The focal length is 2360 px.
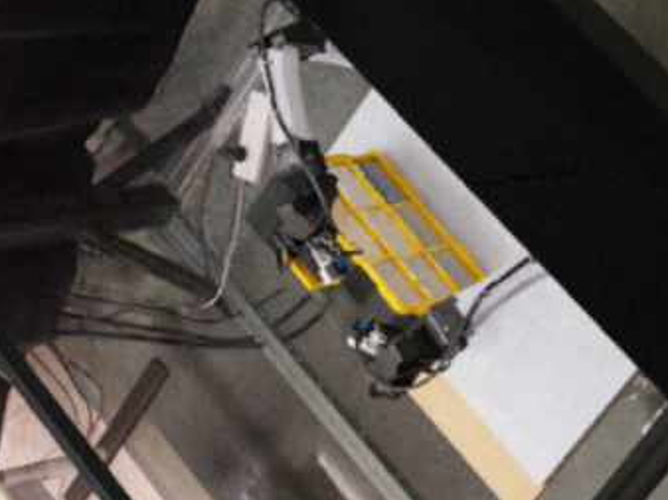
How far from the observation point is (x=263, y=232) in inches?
177.47

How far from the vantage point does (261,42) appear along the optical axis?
4.249 meters

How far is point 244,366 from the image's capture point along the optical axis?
5845mm

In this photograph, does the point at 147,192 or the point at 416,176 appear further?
the point at 147,192

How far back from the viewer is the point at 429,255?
4.520 m

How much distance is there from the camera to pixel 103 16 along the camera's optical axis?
18.104 feet

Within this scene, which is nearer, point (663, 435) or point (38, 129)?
point (663, 435)

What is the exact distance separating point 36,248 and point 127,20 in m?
0.725

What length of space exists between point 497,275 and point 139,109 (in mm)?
2128

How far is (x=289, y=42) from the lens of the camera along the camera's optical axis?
4.237m

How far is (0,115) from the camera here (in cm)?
551.7

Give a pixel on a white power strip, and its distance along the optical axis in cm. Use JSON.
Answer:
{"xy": [255, 143], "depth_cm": 571.0}

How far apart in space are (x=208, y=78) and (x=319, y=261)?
163.6cm

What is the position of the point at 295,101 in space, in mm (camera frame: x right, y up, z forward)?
(-69, 266, 4238)

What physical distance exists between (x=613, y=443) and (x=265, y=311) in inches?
40.20

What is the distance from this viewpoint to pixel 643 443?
2.654 meters

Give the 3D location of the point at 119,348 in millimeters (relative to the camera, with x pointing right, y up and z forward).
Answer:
(-556, -256, 6111)

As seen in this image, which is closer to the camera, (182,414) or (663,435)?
(663,435)
